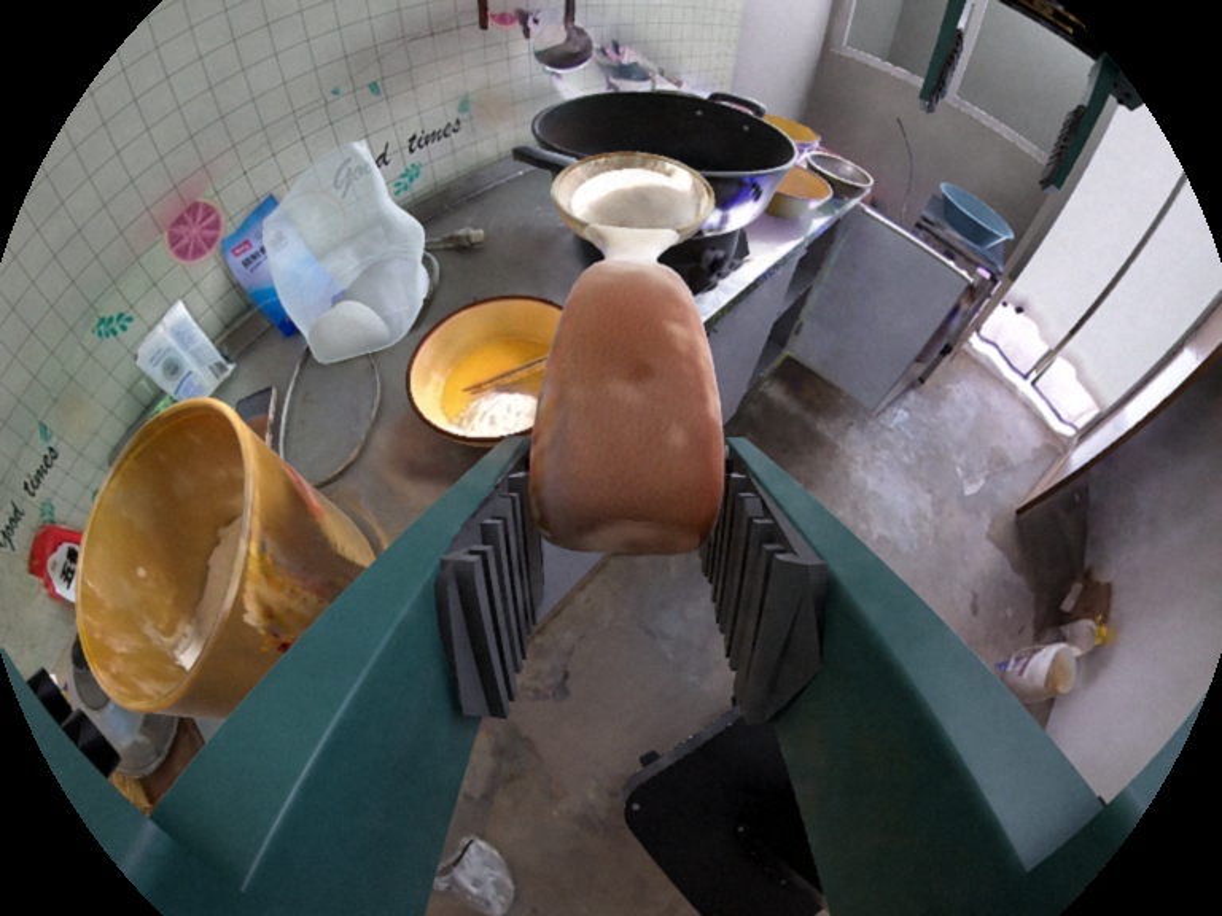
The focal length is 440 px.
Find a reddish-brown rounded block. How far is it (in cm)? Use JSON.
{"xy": [610, 458], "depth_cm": 5.8}
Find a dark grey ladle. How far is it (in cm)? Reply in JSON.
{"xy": [572, 45], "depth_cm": 54.2}
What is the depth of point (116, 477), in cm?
20.8
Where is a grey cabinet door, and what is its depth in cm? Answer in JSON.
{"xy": [861, 342], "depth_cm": 116.6}
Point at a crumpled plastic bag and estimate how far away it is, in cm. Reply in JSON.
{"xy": [476, 880], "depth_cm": 71.1}
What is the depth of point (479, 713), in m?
0.04
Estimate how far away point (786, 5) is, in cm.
86.5
